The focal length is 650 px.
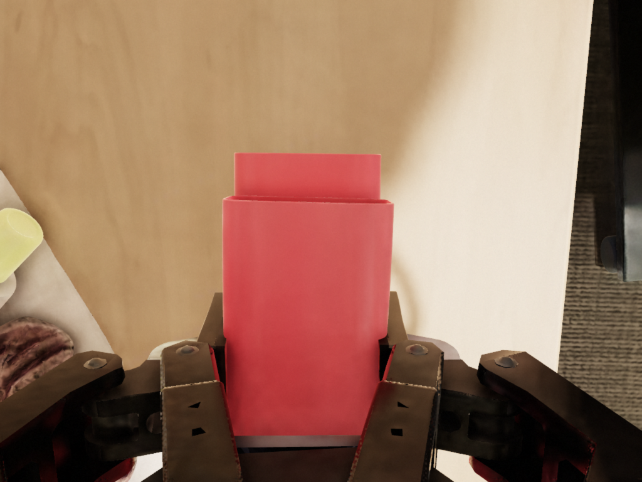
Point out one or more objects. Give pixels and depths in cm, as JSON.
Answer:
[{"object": "red case", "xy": [288, 167], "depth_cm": 17.3}]

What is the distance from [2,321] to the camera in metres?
0.305

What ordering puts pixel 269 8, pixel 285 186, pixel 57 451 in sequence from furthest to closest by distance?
1. pixel 269 8
2. pixel 285 186
3. pixel 57 451

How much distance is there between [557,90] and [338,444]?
8.74 inches

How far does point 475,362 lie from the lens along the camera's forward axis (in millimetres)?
310

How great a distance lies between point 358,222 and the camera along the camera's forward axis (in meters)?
0.154

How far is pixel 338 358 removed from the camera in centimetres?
15.8

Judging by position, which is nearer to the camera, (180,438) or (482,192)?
(180,438)

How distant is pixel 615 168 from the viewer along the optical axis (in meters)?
0.989

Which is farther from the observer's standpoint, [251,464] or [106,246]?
[106,246]

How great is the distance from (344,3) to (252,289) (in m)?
0.172

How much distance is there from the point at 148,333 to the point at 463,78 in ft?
0.607

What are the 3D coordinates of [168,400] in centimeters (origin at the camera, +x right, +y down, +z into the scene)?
(-2.8, 2.9, 12.0)

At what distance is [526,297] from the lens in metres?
0.304

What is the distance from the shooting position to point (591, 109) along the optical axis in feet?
3.420

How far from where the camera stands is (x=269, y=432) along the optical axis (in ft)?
0.528

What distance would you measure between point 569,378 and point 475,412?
1.073 meters

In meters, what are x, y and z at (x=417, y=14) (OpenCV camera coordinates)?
(0.042, -0.098, 0.283)
